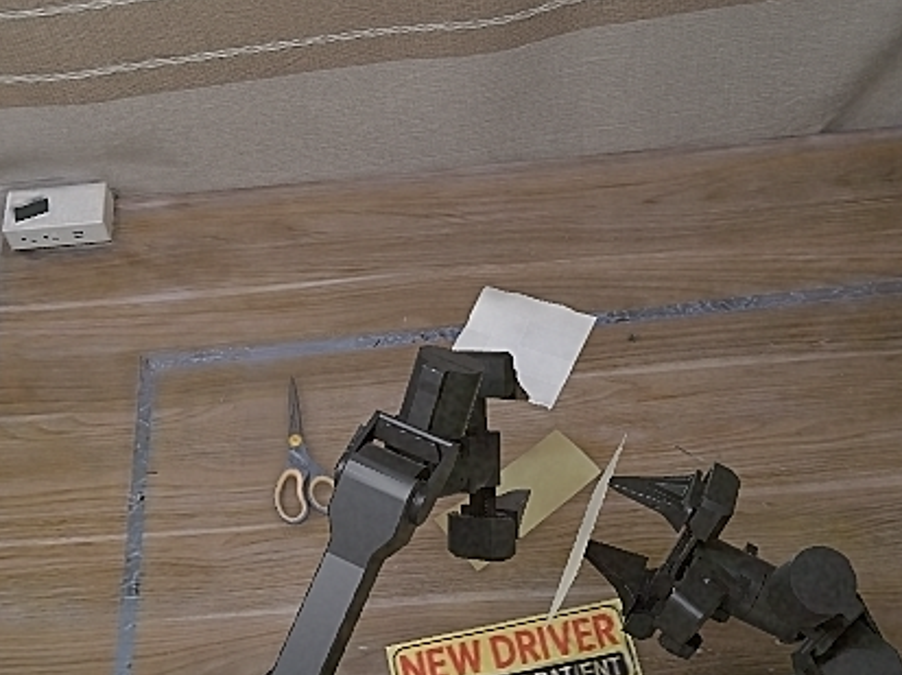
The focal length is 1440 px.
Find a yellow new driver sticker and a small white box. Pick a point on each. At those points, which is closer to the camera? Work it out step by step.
Yellow new driver sticker: at (595, 652), depth ≈ 157.9 cm
Small white box: at (22, 223), depth ≈ 194.7 cm
Depths: 157.9 < 194.7
Answer: yellow new driver sticker
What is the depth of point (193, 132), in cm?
188.9
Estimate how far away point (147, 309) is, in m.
1.904
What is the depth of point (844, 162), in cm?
190.2
